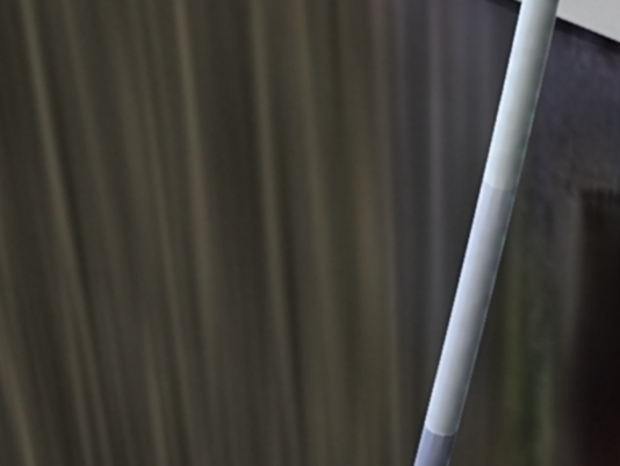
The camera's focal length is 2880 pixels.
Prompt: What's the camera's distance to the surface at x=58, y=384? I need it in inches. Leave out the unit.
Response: 46.3

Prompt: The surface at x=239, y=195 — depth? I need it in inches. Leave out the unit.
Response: 39.3

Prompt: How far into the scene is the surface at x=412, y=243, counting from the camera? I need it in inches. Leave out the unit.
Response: 37.8

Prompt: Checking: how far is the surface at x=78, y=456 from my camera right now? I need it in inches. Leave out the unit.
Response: 47.7

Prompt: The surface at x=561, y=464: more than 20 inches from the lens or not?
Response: yes

